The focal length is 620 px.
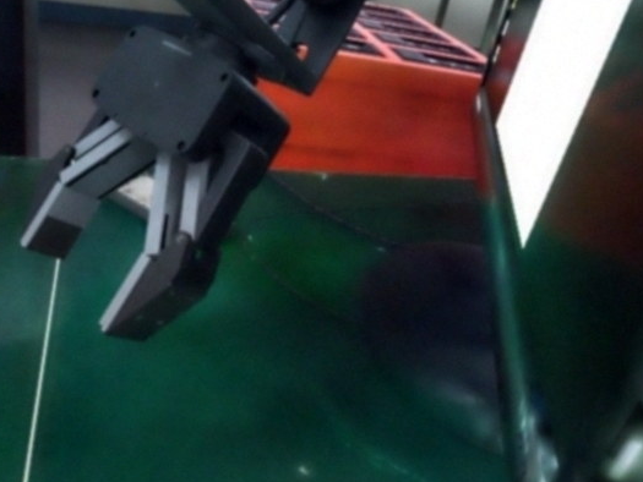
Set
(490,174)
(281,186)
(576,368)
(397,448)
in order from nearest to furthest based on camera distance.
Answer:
(576,368) < (397,448) < (490,174) < (281,186)

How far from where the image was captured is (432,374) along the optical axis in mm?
402

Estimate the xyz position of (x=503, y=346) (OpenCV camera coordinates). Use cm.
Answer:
(8.1, 4.7, 29.4)

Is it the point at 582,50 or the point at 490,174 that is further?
the point at 490,174

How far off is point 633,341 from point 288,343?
0.258 m

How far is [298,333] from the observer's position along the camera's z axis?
419 millimetres

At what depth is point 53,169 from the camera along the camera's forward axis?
306 mm

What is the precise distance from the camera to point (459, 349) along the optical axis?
0.423 m

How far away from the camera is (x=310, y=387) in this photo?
0.379m

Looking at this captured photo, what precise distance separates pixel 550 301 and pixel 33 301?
30.5 cm

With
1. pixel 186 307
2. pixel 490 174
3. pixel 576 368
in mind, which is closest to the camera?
pixel 576 368

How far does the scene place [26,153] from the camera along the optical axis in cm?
92.0

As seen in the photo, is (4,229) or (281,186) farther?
(281,186)

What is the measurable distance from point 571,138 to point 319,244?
26.6 centimetres

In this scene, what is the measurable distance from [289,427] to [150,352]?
0.312ft

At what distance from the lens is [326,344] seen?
41.6cm

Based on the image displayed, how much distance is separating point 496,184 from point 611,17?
14.7cm

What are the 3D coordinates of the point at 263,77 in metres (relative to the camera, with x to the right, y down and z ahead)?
(-0.030, -0.084, 0.311)

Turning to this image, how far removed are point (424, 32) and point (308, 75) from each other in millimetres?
648

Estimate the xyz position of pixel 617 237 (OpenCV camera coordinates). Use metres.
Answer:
(0.095, -0.002, 0.213)

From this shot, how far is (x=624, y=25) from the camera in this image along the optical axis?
26.0 centimetres

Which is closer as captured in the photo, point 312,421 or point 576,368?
point 576,368

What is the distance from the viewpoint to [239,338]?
1.319 feet
